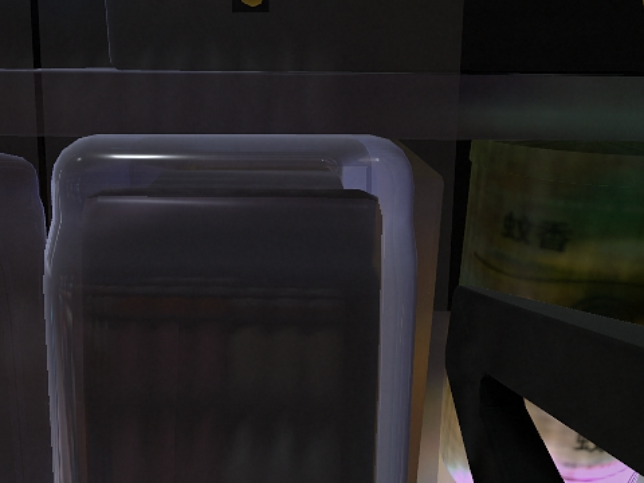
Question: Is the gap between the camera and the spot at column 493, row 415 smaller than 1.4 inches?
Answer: No

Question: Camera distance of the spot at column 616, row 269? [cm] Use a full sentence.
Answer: The spot at column 616, row 269 sits 27.2 centimeters from the camera.

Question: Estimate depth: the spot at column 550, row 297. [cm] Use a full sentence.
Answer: The spot at column 550, row 297 sits 28.5 centimeters from the camera.

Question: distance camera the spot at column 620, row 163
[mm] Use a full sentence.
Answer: The z-distance from the camera to the spot at column 620, row 163 is 256 millimeters.

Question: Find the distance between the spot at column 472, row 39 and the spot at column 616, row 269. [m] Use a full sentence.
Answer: Going straight from the spot at column 472, row 39 to the spot at column 616, row 269 covers 0.132 meters.

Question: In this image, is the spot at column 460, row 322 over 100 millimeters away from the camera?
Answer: No

